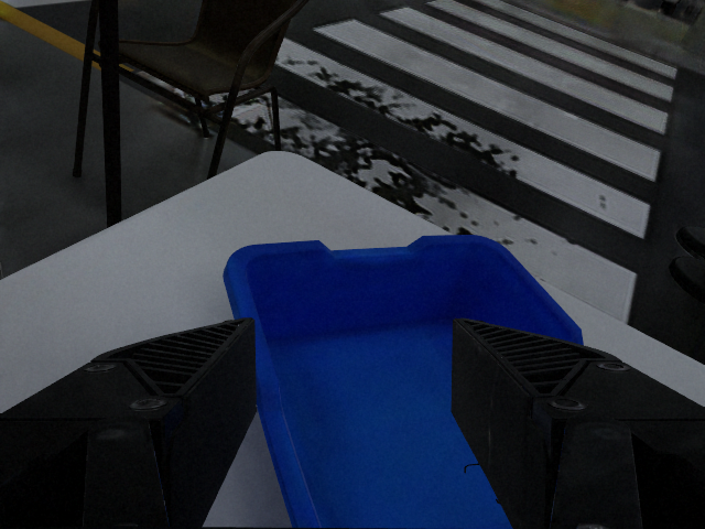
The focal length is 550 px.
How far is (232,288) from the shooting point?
338 millimetres

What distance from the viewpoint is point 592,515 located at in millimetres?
50

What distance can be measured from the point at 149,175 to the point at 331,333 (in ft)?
5.276

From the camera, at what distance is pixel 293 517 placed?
0.251 meters

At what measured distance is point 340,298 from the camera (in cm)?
41.8

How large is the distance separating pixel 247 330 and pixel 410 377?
1.001 ft

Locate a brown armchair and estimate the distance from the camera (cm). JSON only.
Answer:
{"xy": [221, 60], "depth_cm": 174.1}

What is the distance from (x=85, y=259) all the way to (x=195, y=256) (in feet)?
0.280

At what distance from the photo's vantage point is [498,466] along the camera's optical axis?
0.102 meters

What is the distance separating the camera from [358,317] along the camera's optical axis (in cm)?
43.7

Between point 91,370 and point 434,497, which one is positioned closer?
point 91,370

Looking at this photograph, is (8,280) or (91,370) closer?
(91,370)

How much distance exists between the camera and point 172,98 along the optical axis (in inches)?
58.80

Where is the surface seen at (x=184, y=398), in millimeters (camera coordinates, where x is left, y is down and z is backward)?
(26, 21, -85)

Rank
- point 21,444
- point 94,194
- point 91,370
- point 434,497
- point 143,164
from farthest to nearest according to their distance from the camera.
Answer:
point 143,164
point 94,194
point 434,497
point 91,370
point 21,444

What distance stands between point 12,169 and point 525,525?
1.972 m

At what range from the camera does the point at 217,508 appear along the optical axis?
31.2 cm

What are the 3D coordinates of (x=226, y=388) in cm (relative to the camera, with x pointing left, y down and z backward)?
(2.6, 2.5, -11.1)
